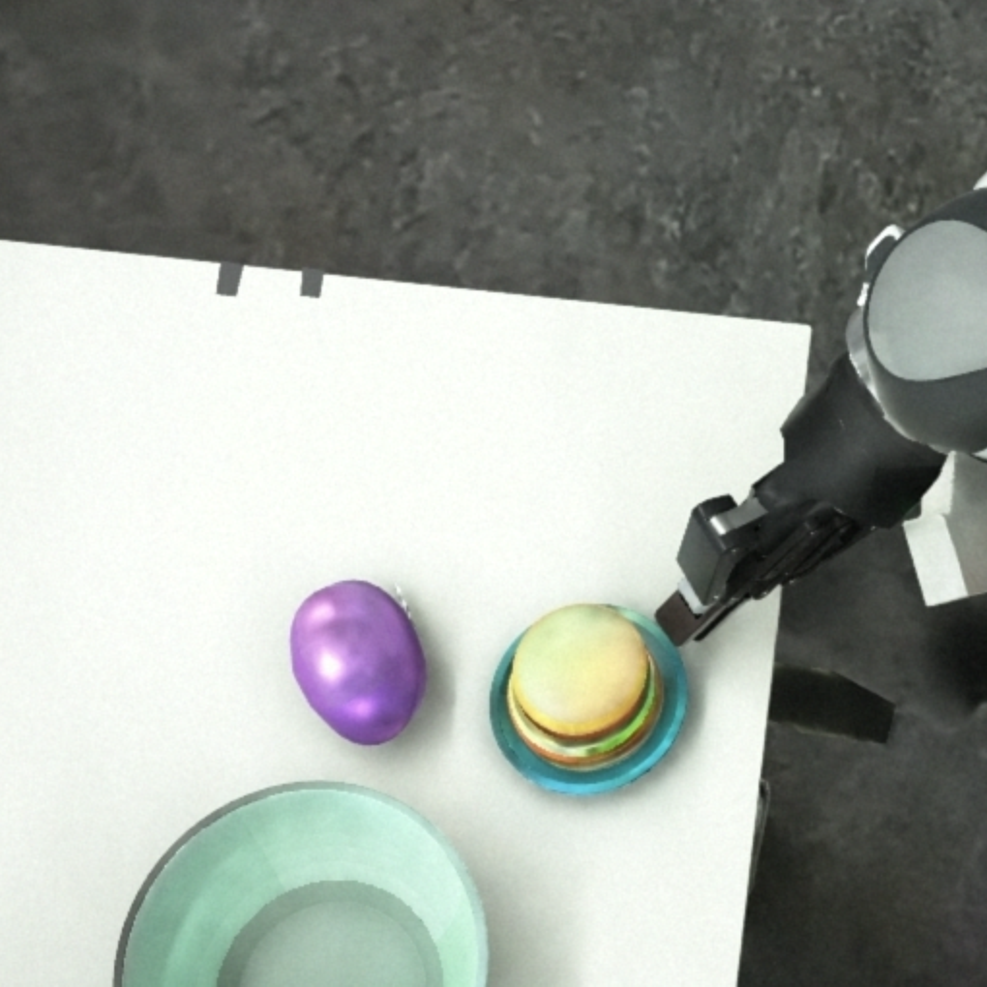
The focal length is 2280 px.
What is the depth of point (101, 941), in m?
1.075
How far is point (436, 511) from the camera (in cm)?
116.5
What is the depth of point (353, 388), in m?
1.195
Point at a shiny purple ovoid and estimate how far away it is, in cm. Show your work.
Location: (335, 649)
Opposite edges: (328, 586), (390, 741)
Span in the image = √((390 - 328)² + (741 - 586)²) = 167 px
True span ≈ 7.9 cm
Depth = focal length · true span / span in the image = 2280 · 7.9 / 167 = 107.9 cm
